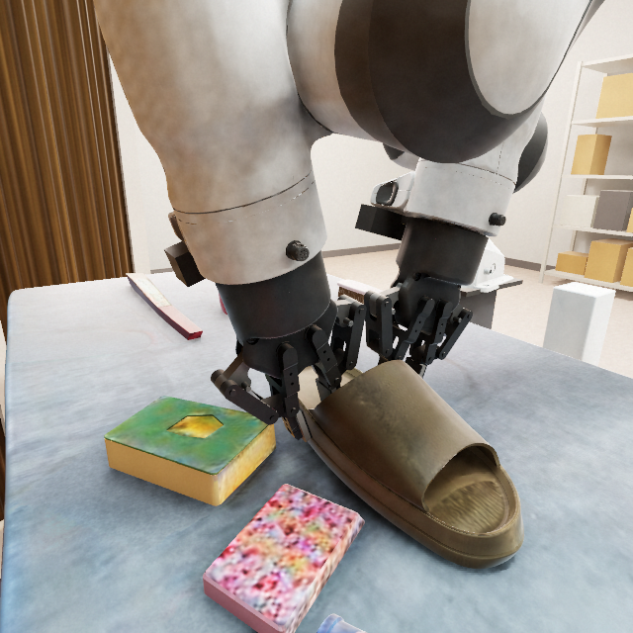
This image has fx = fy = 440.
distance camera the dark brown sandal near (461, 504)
Approximately 30.7 cm.

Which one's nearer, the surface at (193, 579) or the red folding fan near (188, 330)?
The surface at (193, 579).

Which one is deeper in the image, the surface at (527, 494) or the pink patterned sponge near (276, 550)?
The surface at (527, 494).

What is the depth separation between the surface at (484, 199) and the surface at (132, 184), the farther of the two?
Approximately 107.4 cm.

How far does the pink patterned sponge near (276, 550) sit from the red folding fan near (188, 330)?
Approximately 42.4 cm.

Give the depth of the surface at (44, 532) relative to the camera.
Approximately 30.3 cm.

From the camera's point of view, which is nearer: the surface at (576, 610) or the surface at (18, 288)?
The surface at (576, 610).

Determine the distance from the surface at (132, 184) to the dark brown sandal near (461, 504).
Approximately 144.6 cm.

